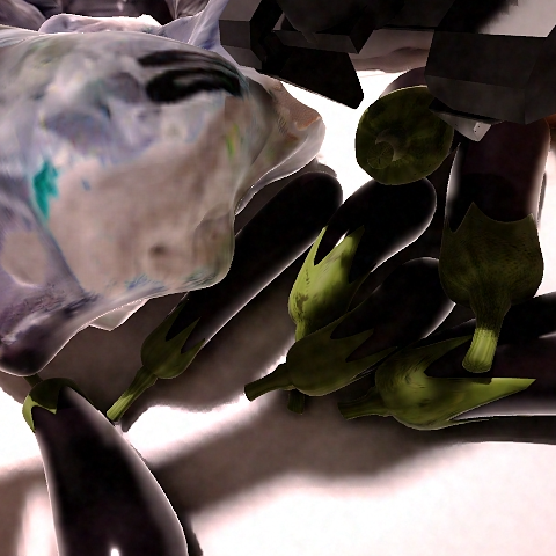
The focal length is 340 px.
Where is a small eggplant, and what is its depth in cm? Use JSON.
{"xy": [327, 350], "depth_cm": 21.0}
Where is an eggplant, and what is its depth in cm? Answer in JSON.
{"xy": [85, 498], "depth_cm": 19.4}
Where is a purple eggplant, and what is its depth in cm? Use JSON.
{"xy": [489, 272], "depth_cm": 18.4}
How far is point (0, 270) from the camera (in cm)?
20.8
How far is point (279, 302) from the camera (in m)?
0.304
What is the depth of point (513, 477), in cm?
18.6
